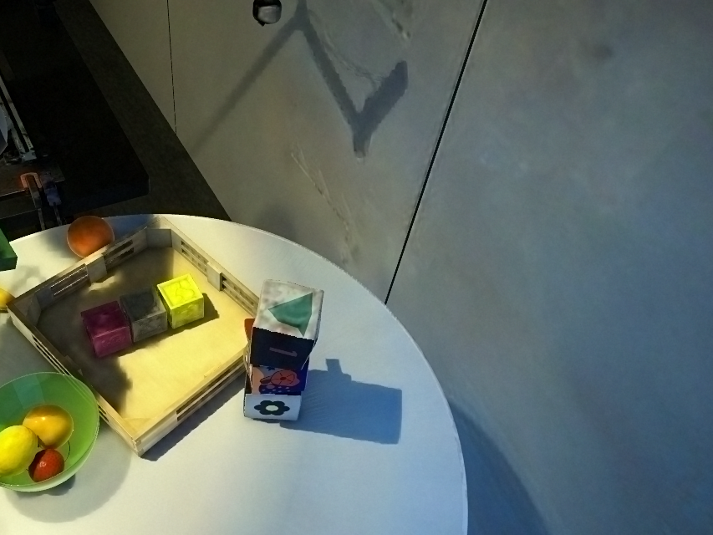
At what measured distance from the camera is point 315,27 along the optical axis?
1.576 metres

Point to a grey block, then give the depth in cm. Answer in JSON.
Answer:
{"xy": [145, 318], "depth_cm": 94.9}

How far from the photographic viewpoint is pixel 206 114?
97.29 inches

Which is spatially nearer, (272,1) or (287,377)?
(287,377)

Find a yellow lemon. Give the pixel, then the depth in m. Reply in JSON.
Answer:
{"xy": [18, 448], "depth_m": 0.780}

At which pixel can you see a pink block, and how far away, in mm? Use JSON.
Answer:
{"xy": [114, 325], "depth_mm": 936}

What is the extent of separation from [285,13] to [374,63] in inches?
16.20

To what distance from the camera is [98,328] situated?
930 millimetres

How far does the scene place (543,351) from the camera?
125.0 centimetres

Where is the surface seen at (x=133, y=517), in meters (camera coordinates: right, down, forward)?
(-0.288, 0.321, 0.827)

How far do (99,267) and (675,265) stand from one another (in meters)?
0.879

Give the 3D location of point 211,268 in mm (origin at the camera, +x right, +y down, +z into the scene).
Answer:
(-234, 2, 1040)

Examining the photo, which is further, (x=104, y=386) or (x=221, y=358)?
(x=221, y=358)

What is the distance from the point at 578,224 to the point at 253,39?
121.8cm

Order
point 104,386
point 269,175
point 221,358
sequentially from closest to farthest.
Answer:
point 104,386, point 221,358, point 269,175

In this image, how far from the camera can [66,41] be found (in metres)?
1.516

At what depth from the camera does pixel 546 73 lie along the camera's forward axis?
102.7 centimetres

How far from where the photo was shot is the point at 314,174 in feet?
6.044

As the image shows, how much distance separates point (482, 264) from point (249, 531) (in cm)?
71.7

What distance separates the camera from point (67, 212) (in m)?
1.219
